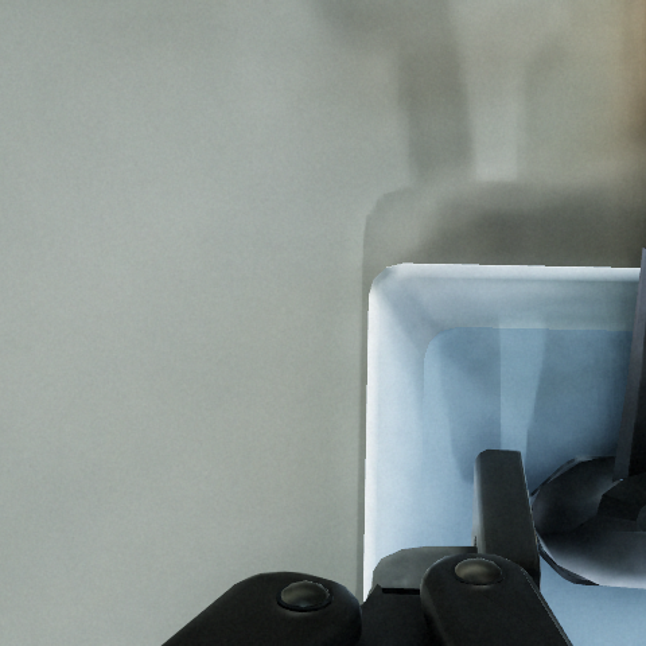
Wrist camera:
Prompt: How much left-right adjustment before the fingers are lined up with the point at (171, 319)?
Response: left by 2.9 inches

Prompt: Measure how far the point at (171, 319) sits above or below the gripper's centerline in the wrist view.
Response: up by 0.8 inches

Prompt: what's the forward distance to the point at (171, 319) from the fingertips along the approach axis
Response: about 1.0 inches

